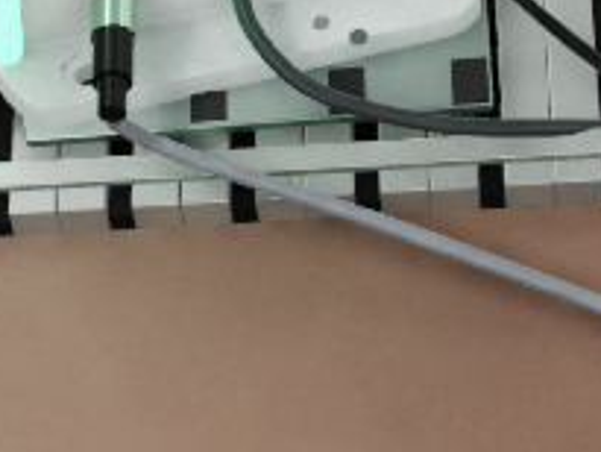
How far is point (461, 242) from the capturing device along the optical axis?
1100 millimetres

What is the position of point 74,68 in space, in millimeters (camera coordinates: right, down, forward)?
(-74, -51, 1119)

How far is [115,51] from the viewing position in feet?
3.528

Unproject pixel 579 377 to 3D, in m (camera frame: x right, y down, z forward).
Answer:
(0.086, 0.047, 1.066)

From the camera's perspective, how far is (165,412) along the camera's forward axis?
1071 millimetres

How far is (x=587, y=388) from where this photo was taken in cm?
106.3

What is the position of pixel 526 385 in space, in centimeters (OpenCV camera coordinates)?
(7.0, 5.0, 106.5)

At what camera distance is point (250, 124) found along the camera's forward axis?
3.638 ft

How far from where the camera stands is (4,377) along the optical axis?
1.084m

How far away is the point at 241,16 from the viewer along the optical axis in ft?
3.588

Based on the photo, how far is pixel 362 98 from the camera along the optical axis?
3.636 feet

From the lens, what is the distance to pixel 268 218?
110.9cm
